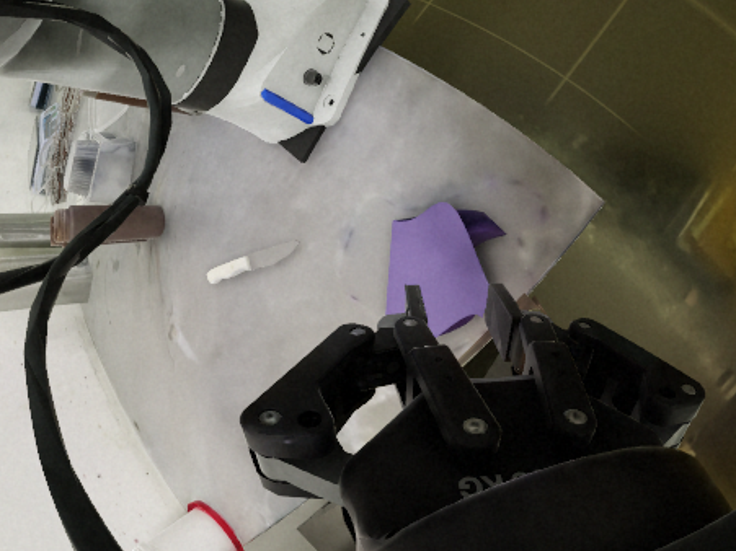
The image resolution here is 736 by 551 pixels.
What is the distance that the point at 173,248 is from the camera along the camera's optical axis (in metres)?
0.528

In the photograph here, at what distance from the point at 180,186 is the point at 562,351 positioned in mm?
563

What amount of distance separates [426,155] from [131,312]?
2.253 feet

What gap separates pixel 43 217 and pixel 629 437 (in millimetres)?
1239

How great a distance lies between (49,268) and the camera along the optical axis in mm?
70

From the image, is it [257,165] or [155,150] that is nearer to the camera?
[155,150]

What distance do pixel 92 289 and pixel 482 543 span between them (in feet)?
3.669

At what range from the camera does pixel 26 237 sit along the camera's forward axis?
27.00 inches

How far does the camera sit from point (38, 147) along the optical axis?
95.3 centimetres

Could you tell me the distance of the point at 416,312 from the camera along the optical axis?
140 mm

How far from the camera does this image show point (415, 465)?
7.0cm

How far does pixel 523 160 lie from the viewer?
0.849ft

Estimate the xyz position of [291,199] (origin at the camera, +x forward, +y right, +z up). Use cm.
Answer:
(38.4, -8.4, 8.3)

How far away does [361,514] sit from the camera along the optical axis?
0.198 feet

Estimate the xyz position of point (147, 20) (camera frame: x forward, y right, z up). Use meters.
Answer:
(0.175, -0.155, 0.176)

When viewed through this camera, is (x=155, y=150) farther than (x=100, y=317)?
No

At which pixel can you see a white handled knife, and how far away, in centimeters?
(258,258), 41.2 centimeters
